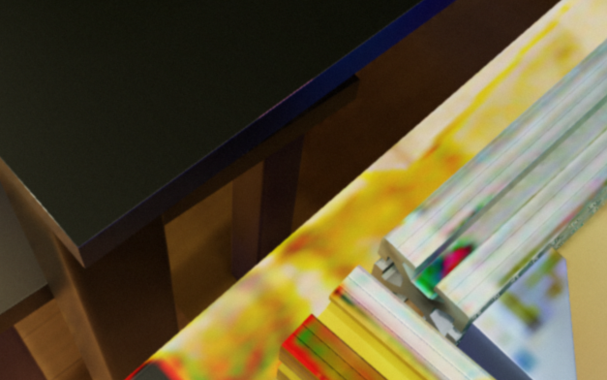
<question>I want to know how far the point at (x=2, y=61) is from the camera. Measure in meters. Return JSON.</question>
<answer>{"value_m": 0.459}</answer>
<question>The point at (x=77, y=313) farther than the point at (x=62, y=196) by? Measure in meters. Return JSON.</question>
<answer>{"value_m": 0.228}</answer>
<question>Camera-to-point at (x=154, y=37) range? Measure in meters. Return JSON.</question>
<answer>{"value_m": 0.468}</answer>
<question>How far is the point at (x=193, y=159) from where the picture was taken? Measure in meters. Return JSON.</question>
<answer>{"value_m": 0.446}</answer>
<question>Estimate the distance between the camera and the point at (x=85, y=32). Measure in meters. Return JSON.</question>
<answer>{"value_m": 0.467}</answer>
